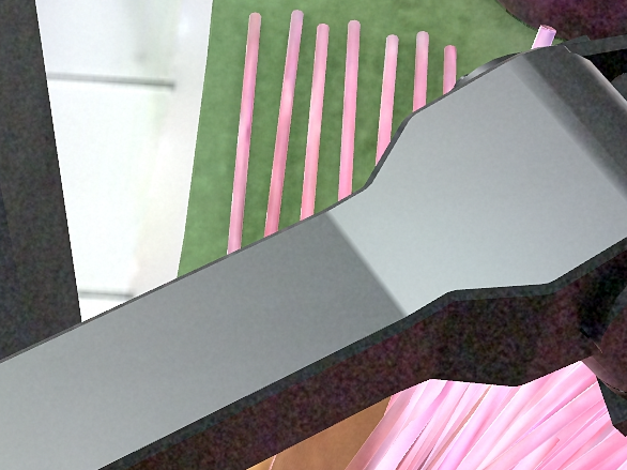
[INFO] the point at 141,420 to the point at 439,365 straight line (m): 0.09
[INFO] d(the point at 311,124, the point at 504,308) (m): 0.53
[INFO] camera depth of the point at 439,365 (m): 0.48
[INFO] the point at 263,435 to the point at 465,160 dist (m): 0.08
